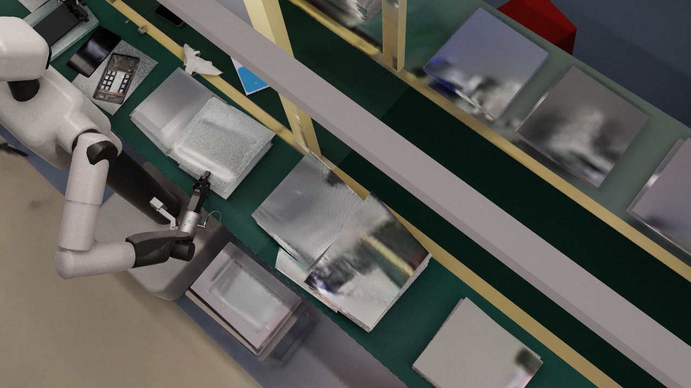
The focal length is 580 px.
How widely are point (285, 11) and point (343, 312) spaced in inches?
44.30

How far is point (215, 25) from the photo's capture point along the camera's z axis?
858 mm

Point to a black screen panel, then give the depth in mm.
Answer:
(82, 65), 2123 mm

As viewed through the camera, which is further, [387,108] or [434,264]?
[387,108]

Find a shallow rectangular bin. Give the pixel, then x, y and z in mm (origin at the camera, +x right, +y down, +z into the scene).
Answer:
(241, 294), at (-388, 374, 2170)

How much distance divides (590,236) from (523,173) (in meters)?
0.280

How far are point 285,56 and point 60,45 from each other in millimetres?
1673

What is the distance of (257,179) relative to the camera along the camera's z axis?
1.932m

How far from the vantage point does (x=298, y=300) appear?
2.127 meters

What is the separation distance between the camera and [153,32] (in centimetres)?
215.9

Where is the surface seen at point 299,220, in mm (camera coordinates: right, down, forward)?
(-141, 80, 1780)

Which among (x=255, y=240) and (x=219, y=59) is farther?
(x=219, y=59)

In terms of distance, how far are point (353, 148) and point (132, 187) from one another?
1454 millimetres

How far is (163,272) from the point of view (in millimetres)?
2374

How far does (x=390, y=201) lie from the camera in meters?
1.878

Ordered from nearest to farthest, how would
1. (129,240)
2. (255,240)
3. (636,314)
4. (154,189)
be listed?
1. (636,314)
2. (129,240)
3. (255,240)
4. (154,189)

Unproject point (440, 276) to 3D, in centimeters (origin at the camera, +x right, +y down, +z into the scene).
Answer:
(29.1, 25.3, 178.2)

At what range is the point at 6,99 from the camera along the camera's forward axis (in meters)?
1.507

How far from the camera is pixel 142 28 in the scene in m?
2.150
